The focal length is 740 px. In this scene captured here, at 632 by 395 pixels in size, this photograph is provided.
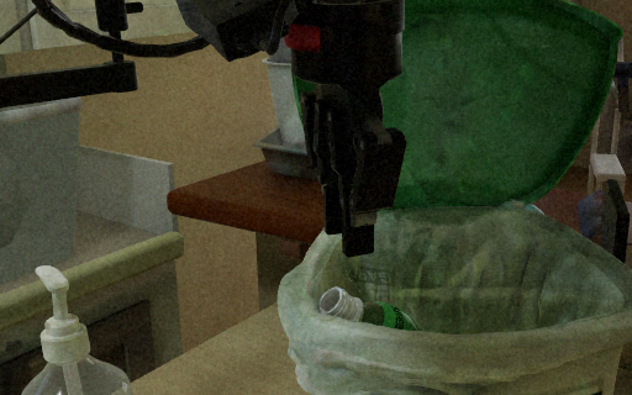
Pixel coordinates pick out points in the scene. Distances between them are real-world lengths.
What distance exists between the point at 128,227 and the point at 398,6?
3.429 feet

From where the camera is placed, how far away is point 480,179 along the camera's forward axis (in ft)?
2.279

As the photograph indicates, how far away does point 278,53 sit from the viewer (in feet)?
3.937

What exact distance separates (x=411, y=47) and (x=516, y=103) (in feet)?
0.360

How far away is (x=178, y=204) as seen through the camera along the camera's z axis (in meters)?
1.088

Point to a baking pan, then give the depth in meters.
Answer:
(289, 159), 1.136 meters

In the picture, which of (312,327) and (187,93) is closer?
(312,327)

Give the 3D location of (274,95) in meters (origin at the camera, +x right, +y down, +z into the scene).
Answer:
(-0.069, -0.170, 1.238)

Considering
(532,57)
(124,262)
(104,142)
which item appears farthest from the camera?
(104,142)

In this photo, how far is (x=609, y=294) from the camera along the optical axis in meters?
0.594

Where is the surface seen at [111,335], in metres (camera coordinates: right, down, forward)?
(-0.350, 0.236, 1.270)

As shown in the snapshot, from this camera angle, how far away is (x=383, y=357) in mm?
521

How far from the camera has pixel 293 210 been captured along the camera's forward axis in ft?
3.291

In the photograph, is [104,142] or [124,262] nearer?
[124,262]

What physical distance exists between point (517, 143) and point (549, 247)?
0.098 meters

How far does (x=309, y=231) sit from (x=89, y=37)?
505mm

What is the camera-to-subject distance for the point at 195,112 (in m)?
2.260

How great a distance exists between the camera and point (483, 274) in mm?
692
